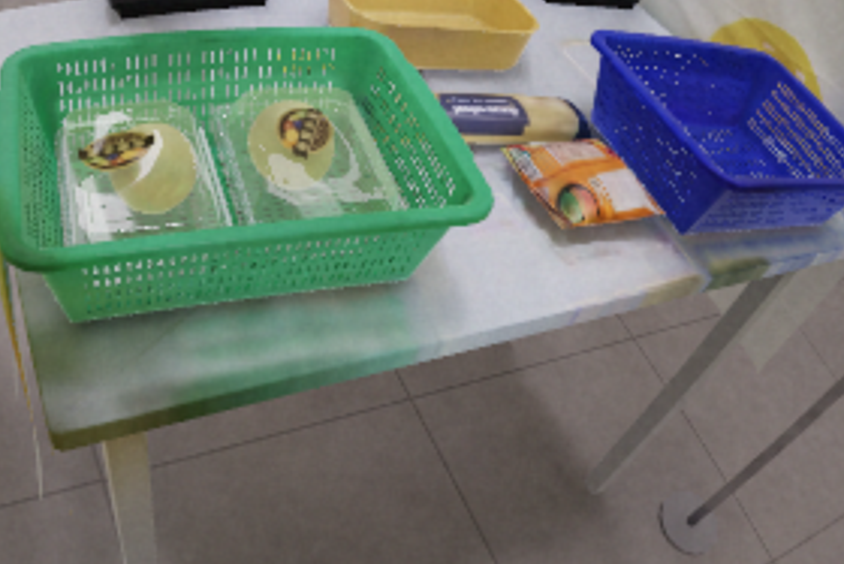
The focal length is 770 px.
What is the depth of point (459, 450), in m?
1.44
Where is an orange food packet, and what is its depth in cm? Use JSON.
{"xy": [574, 179], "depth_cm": 69.3}
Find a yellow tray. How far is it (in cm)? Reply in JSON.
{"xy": [465, 31], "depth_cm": 77.4}
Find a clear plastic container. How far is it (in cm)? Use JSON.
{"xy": [333, 185], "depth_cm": 56.6}
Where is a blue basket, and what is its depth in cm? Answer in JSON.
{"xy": [679, 107], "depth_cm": 85.2}
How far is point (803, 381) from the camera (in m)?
1.72
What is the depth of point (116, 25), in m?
0.79
